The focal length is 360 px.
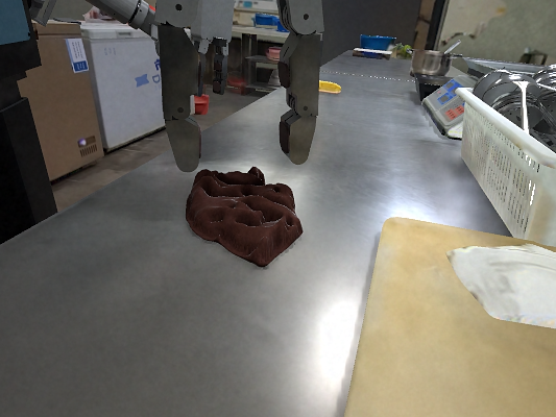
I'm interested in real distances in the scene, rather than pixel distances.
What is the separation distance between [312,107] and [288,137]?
1.49 inches

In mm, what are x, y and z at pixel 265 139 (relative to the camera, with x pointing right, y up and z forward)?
(-23, 131, 675)

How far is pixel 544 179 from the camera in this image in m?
0.326

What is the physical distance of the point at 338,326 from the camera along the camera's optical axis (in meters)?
0.268

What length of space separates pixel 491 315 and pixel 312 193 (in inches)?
10.46

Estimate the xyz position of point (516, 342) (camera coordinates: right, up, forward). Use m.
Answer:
(0.163, -0.091, 0.234)

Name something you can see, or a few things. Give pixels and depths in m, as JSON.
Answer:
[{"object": "brown cloth", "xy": [241, 218], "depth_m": 0.360}]

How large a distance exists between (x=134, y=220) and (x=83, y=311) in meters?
0.134

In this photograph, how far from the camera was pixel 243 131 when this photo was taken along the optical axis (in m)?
0.708

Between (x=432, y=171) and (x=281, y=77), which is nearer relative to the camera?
(x=281, y=77)

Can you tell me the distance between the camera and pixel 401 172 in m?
0.564

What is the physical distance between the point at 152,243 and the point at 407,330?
0.244 m

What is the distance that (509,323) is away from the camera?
249 mm

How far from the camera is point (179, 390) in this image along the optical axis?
0.219 m

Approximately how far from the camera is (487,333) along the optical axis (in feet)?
0.791

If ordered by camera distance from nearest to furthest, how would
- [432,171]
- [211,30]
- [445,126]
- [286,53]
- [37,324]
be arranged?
[37,324]
[286,53]
[432,171]
[445,126]
[211,30]

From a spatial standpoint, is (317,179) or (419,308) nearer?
(419,308)

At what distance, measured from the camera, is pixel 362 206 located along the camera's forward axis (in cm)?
44.8
